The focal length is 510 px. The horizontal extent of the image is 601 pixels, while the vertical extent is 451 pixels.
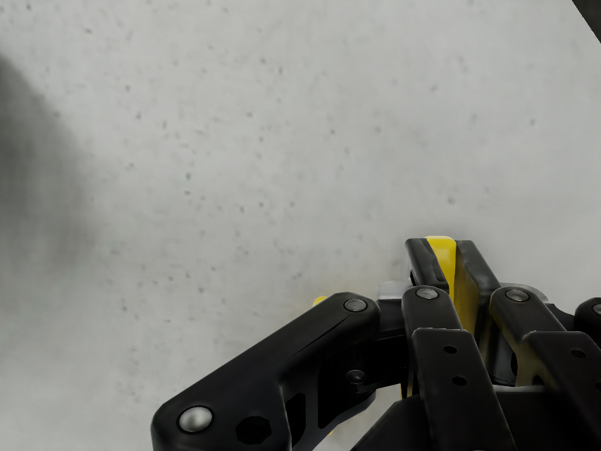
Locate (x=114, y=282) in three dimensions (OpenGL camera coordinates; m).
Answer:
(-0.071, -0.022, -0.198)

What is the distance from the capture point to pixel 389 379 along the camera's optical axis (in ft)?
0.399

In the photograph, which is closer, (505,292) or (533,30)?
(505,292)

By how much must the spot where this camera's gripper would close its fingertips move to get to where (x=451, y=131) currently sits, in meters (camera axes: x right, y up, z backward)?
(0.007, 0.046, -0.007)

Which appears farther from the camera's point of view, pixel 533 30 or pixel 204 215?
pixel 204 215

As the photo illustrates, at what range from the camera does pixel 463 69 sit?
0.168 metres

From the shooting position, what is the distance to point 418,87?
6.74 inches

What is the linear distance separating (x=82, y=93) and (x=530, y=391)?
0.543ft

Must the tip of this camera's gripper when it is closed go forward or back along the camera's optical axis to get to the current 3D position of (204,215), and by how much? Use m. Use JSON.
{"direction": "forward", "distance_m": 0.021}

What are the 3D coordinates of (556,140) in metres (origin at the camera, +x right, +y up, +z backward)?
(0.089, 0.029, -0.173)

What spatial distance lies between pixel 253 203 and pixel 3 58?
0.098 m

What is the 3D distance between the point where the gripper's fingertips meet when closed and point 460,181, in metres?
0.033

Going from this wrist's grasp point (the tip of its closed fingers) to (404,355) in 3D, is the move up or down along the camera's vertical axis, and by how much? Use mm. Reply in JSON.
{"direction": "down", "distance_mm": 18}

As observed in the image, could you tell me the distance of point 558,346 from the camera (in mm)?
94

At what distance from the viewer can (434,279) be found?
0.135 meters

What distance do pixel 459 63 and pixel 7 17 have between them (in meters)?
0.152

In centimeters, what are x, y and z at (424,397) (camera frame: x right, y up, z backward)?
(2.1, -2.9, -8.4)

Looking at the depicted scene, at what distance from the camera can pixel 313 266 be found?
19.1cm

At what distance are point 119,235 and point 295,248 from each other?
6.6cm

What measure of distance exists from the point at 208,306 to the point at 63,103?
3.51 inches

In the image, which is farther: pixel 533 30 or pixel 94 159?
pixel 94 159

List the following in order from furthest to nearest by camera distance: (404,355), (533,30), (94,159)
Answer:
(94,159)
(533,30)
(404,355)

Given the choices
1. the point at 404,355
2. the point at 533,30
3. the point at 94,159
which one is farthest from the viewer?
the point at 94,159

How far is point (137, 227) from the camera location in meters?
0.192

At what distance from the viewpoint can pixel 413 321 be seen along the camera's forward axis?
11.0cm

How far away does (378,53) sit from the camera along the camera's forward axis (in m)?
0.169

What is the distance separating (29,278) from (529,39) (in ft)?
0.658
